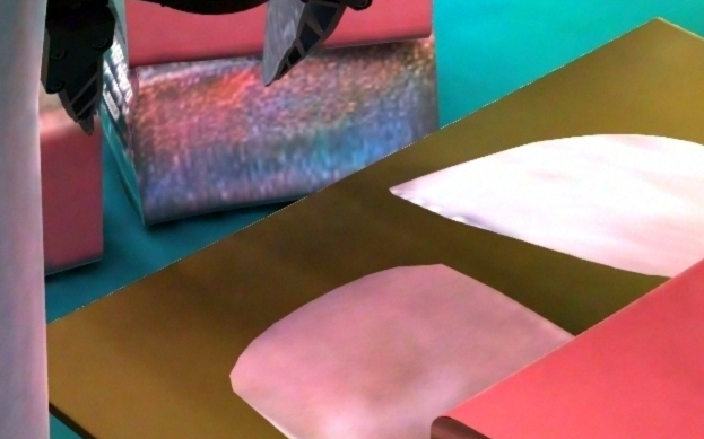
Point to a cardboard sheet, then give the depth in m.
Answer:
(166,424), 0.791 m

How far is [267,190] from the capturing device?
1.028m

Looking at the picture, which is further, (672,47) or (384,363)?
(672,47)

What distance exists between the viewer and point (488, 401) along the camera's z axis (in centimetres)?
68.9

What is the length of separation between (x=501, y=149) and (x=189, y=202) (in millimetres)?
154

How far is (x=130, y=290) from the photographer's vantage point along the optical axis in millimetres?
856

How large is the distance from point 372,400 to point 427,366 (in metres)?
0.025

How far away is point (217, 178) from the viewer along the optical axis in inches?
40.11

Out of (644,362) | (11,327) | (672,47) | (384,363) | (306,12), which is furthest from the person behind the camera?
(672,47)

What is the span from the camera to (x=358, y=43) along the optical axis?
100.2 cm

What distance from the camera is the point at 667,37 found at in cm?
100.4

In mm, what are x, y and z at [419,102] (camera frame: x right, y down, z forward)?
(28, -49, 1030)

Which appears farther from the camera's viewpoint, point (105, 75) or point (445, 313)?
point (105, 75)

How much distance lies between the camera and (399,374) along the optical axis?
2.649ft

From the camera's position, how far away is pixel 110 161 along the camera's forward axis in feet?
3.517

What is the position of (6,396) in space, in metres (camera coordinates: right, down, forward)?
(-0.072, 0.037, 0.514)

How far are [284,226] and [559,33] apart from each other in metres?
0.316

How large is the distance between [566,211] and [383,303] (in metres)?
0.088
